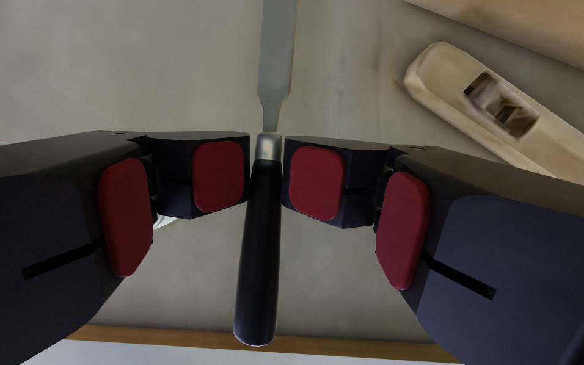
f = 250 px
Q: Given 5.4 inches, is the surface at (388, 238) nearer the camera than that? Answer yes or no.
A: Yes
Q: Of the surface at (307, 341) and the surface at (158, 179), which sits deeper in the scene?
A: surface at (307, 341)
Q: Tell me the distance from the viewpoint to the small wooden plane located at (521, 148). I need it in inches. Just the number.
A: 8
